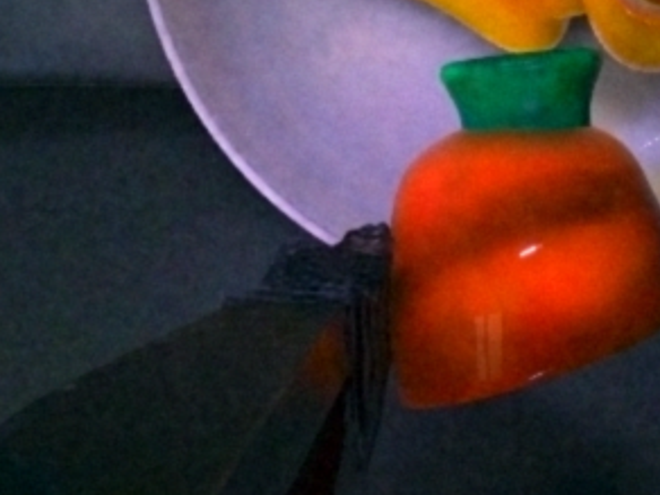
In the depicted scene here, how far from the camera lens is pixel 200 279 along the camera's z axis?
21.0cm

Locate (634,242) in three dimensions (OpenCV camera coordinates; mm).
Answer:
(33, 0, 130)

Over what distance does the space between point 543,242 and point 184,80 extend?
6.8 cm

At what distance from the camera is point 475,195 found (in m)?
0.130

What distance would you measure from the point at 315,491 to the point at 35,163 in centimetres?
11.0

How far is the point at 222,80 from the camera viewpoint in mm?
191

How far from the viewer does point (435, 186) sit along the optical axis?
0.134m

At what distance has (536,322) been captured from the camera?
0.417 feet

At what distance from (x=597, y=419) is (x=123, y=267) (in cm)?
8.7

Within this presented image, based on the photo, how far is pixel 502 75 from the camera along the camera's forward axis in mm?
132

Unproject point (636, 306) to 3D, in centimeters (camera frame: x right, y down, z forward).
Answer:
(3.3, 0.6, 13.0)

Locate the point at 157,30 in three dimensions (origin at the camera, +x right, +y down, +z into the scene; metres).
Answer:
(-0.025, -0.031, 0.174)

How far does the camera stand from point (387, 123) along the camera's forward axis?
0.664 ft

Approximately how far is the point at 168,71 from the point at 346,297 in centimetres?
7.8

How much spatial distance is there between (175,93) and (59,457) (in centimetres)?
13.1

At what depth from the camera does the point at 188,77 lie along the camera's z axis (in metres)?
0.174

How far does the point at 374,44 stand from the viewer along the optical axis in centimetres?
20.1

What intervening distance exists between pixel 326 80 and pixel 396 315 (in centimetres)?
7.3
